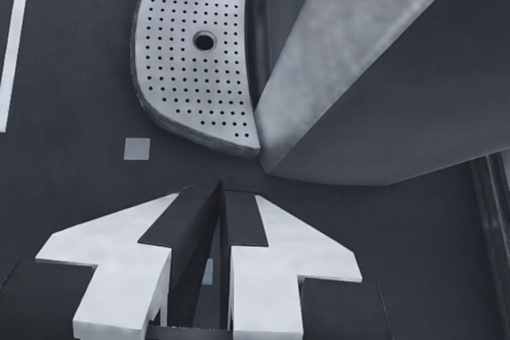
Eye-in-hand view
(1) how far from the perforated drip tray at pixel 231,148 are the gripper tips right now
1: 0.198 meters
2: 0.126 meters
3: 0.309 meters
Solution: 1
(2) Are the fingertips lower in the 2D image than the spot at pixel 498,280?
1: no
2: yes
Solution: 1
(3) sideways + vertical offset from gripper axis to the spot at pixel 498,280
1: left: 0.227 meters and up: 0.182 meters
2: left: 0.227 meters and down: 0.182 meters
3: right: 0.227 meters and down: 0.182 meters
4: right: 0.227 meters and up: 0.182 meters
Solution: 3
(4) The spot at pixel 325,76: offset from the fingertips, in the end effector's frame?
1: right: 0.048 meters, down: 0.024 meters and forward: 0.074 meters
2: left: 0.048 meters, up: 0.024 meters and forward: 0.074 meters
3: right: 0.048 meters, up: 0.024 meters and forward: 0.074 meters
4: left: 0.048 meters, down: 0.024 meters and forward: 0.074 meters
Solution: 3
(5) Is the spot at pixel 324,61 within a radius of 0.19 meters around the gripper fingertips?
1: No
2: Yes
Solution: 2
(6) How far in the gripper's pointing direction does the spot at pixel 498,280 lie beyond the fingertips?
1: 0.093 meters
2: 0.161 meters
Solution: 2
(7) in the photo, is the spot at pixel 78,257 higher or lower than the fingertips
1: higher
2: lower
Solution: 2
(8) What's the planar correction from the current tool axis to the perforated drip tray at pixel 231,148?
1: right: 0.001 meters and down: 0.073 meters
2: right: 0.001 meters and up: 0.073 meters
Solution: 1
